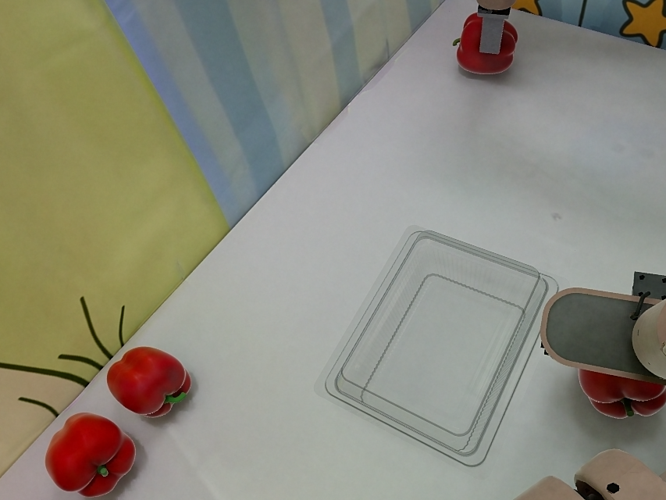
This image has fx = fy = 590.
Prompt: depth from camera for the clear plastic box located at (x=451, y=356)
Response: 55.2cm

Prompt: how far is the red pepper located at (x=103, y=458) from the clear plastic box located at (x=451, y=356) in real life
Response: 35.9cm

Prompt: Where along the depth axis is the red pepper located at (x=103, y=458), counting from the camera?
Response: 58.6cm

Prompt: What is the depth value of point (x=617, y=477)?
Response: 21.0cm

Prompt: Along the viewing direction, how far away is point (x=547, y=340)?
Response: 39.4cm

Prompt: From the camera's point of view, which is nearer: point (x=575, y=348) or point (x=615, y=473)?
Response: Point (x=615, y=473)

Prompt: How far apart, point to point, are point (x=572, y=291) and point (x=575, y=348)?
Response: 3.8cm

